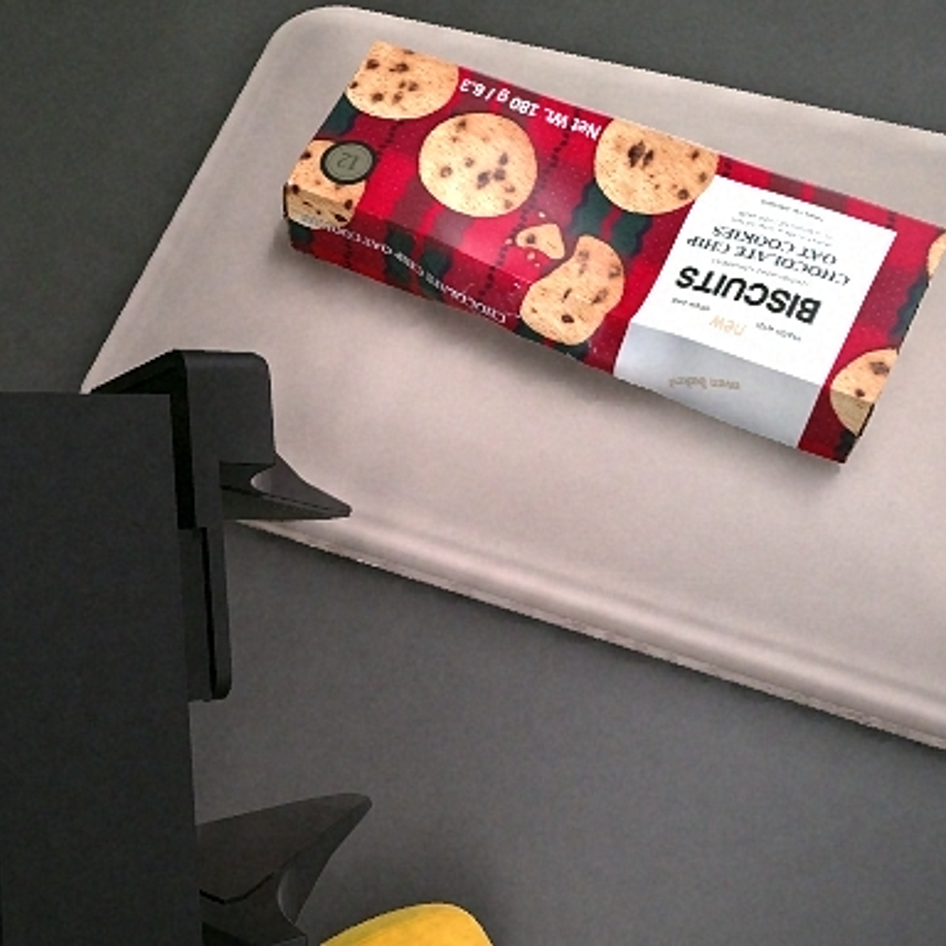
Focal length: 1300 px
How long is the cookie box at pixel 427,181 from one end to the other in m?
=> 0.231 m
I'd like the distance from the camera to the cookie box at pixel 427,181. (in m)
=> 0.499 m
